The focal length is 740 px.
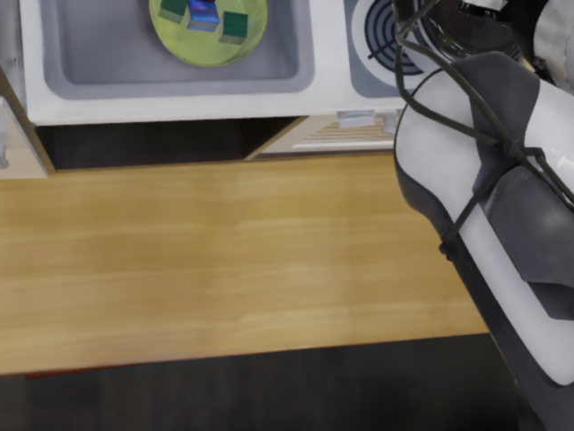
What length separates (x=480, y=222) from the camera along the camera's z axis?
14.22 inches

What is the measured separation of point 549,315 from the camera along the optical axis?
309 millimetres

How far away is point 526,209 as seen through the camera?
1.108 ft

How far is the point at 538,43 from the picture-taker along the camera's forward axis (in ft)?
1.667

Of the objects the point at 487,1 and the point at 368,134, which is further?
the point at 368,134

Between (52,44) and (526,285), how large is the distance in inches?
19.79

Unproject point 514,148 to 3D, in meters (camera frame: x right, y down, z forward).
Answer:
(0.108, -0.032, 0.350)

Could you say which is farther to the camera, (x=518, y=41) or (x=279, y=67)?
(x=279, y=67)

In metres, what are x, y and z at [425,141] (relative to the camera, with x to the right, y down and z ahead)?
(0.077, -0.041, 0.409)

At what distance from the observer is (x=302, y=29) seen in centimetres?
72.8

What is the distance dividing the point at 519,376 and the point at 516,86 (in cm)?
15.9

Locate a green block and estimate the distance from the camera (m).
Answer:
(229,28), 0.755 m

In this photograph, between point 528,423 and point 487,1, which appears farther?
point 528,423

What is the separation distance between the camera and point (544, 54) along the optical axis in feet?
1.645

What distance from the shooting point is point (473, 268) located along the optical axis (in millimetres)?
355

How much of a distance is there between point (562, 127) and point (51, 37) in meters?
0.465

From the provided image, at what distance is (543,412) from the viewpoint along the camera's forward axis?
30.2cm

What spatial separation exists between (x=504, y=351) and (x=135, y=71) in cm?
54.0
